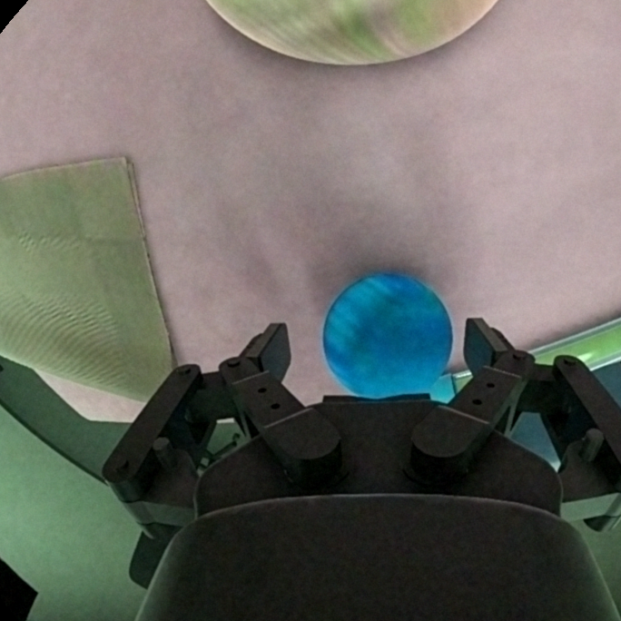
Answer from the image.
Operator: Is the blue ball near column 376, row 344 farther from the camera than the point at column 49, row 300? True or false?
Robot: false
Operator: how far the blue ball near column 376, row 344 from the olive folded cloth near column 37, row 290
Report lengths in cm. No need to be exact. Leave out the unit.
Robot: 28
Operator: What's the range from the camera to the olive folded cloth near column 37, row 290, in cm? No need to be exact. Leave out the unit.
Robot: 21
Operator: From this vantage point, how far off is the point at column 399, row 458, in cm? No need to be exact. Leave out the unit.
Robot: 6
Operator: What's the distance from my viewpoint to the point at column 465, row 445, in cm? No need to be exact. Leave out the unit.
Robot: 5
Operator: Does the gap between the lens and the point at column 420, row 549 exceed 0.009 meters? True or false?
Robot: true
